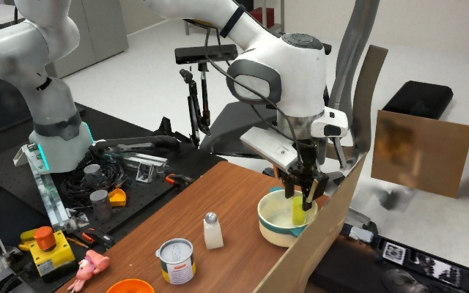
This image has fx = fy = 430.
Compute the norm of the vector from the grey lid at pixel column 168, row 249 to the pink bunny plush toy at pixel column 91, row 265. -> Roughly 156 mm in a straight line.
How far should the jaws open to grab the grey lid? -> About 67 mm across.
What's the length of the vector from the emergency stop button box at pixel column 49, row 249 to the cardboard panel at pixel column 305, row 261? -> Somewhere around 529 mm.
